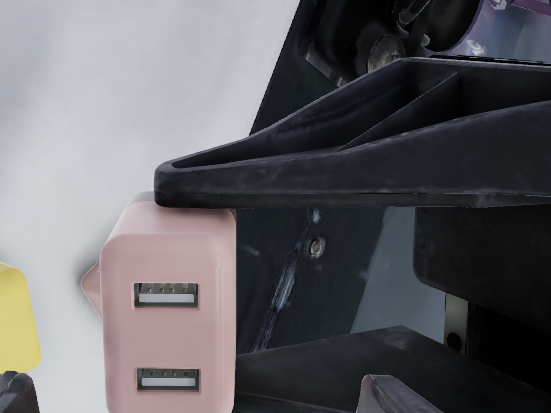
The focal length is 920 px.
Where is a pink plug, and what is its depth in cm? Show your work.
Location: (172, 344)
Edge pixels: (101, 309), (235, 309)
Size in pixels = 235 - 101 = 134 px
True size ≈ 2.7 cm
Depth = focal length · true size / size in pixels = 920 · 2.7 / 134 = 18.5 cm
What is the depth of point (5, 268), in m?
0.334
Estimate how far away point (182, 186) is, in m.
0.196
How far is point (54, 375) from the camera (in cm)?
38.5
